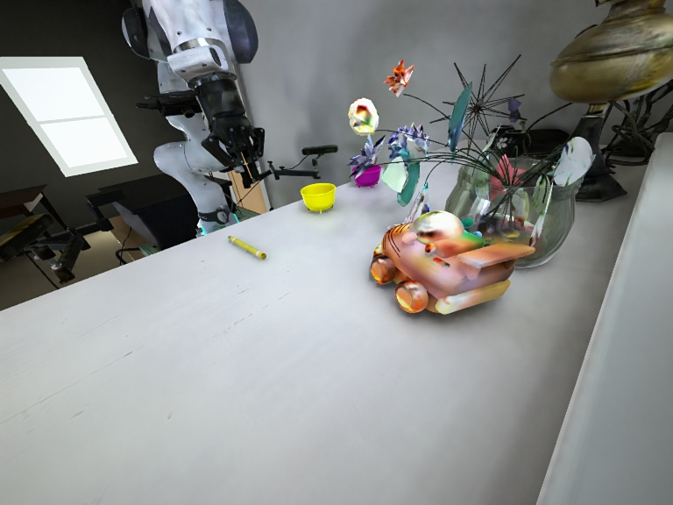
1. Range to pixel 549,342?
172mm
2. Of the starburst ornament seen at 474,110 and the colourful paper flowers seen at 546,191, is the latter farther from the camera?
no
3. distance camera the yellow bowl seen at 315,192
429mm
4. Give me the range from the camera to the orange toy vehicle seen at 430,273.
184mm
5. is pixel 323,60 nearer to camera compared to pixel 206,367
no
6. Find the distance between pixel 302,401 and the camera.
154mm
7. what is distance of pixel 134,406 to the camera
162mm
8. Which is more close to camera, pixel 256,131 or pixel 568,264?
pixel 568,264
